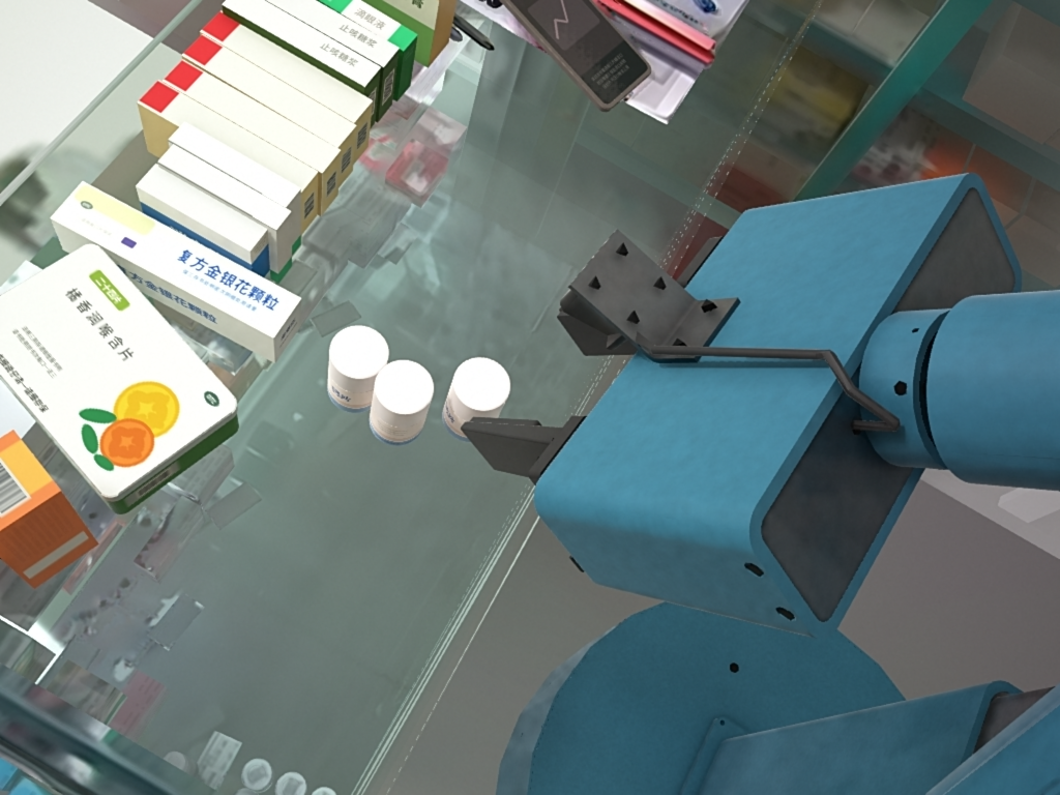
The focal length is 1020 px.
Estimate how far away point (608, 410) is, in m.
0.311
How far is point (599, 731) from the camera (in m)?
1.256
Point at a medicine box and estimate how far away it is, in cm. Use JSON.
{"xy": [222, 33], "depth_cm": 79.0}
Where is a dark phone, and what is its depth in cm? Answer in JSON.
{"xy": [610, 81], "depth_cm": 91.1}
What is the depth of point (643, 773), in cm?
124.7
